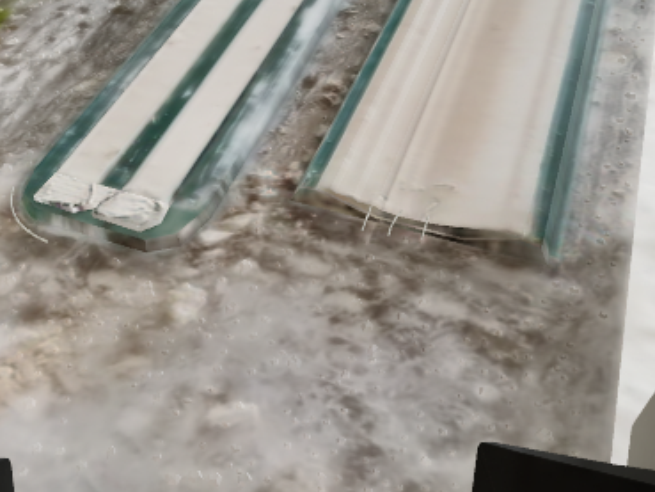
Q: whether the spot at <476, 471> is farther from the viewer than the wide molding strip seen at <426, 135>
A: No.
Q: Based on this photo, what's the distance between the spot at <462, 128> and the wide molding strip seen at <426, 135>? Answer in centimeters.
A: 2.4 centimeters.
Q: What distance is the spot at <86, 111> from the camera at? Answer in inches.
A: 20.4 inches.
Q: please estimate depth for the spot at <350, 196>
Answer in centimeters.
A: 45.4 centimeters.
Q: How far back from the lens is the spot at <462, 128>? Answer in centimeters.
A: 51.4 centimeters.
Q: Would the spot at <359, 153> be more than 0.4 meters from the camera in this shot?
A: Yes.
